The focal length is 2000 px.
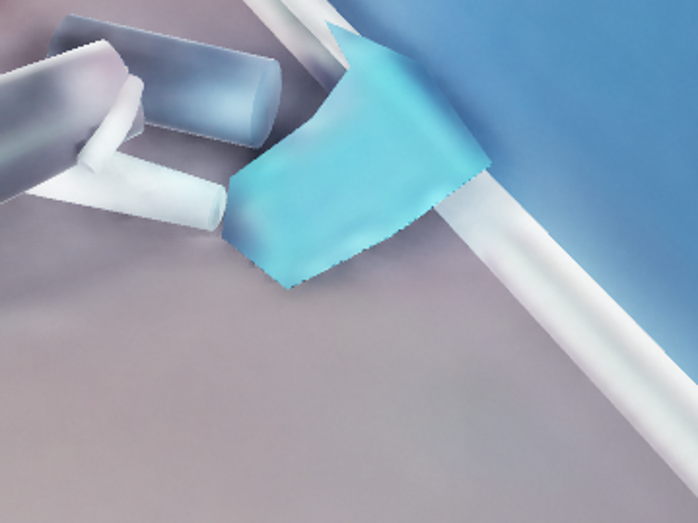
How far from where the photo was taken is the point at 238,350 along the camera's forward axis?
253 millimetres

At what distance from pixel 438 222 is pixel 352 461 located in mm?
46

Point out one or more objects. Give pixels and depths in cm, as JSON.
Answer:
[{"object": "turquoise paper scrap", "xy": [306, 207], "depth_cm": 26.8}]

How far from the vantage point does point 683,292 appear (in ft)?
0.787

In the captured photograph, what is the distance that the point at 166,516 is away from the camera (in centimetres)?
23.2

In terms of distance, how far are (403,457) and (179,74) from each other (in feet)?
0.226

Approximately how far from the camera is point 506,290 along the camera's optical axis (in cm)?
26.3

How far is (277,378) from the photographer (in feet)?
0.819

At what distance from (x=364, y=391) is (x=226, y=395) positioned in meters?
0.017

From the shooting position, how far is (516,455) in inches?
9.48

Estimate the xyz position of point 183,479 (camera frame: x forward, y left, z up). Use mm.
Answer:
(237, 20, -26)

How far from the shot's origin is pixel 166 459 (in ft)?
0.784

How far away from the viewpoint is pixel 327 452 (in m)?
0.240

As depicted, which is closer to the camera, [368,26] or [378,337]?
[378,337]

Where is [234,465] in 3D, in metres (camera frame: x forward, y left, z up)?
(0.238, 0.014, -0.024)

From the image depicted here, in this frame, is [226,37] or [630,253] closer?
[630,253]

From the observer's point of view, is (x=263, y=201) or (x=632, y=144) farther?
(x=263, y=201)

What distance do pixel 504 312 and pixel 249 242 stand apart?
0.116 ft
